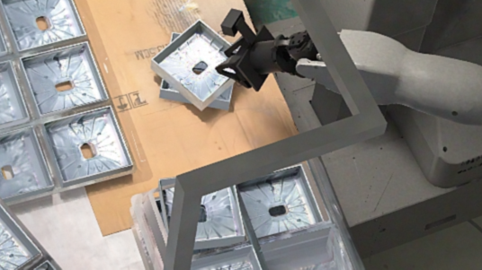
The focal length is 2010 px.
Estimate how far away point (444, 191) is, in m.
4.225
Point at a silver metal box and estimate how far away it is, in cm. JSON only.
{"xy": [185, 55], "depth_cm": 375.1}
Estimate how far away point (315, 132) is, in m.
2.435
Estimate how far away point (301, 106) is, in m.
4.311
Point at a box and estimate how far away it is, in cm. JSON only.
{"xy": [101, 120], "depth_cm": 368.0}
